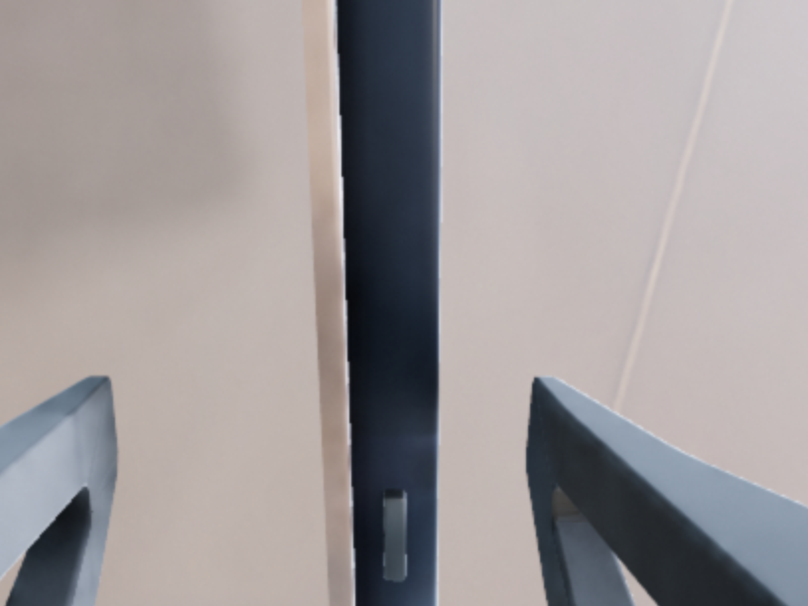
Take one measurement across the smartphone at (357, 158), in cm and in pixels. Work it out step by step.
Actual size ≈ 1.5 cm
Edges: (309, 158), (440, 158)
Apparent size = 440 - 309 = 131 px
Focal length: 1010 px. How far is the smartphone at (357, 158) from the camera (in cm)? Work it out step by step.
Depth = focal length × actual size / apparent size = 1010 × 1.5 / 131 = 11.6 cm
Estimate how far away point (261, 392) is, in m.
0.423
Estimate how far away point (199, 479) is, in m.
0.416
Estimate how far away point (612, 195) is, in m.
0.492
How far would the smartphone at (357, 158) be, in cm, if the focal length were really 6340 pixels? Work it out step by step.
Depth = focal length × actual size / apparent size = 6340 × 1.5 / 131 = 72.6 cm
